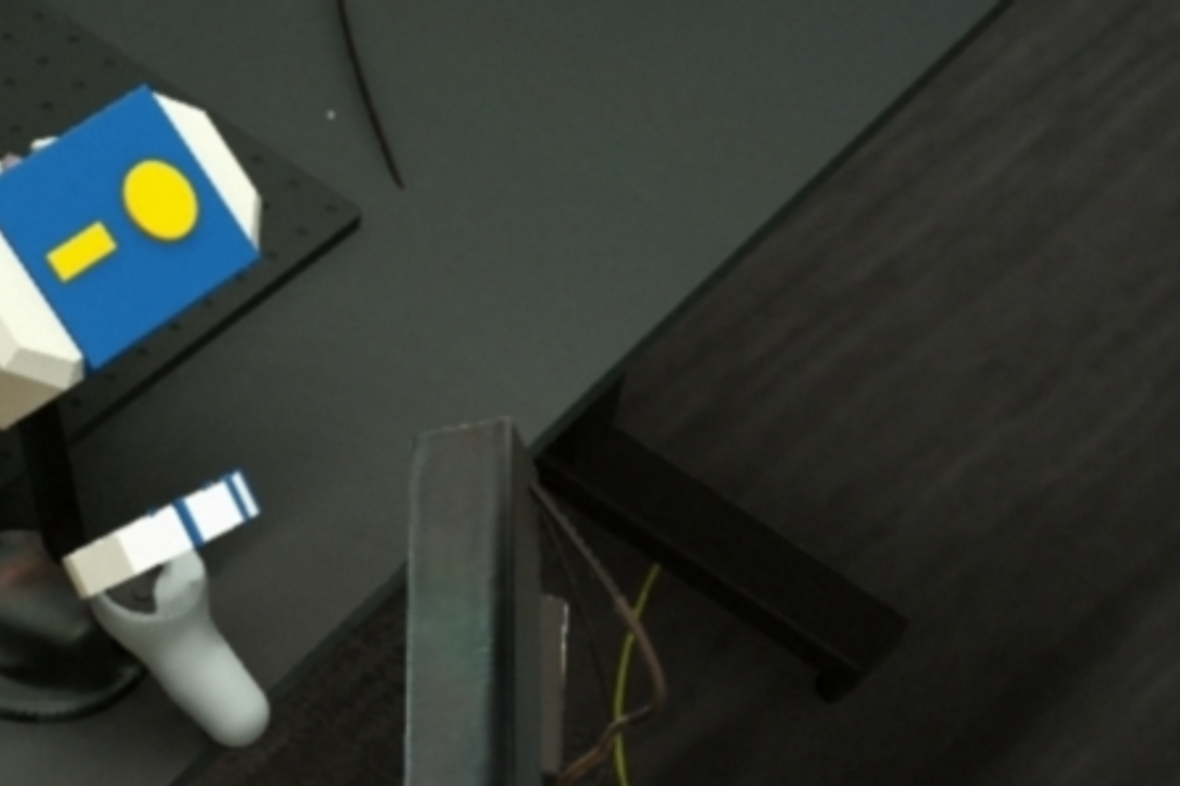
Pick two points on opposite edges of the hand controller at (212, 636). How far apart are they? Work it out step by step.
True span ≈ 11.8 cm
Edges: (149, 509), (261, 733)
Span in the image = √((261 - 149)² + (733 - 509)²) = 250 px
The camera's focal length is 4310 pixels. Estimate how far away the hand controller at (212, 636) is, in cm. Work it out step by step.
Distance = focal length × true span / span in the image = 4310 × 11.8 / 250 = 203.4 cm
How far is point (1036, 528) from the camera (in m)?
3.244
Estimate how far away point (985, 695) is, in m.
3.123
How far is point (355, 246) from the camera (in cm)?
224.6
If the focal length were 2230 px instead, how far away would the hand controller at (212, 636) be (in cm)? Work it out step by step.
Distance = focal length × true span / span in the image = 2230 × 11.8 / 250 = 105.3 cm
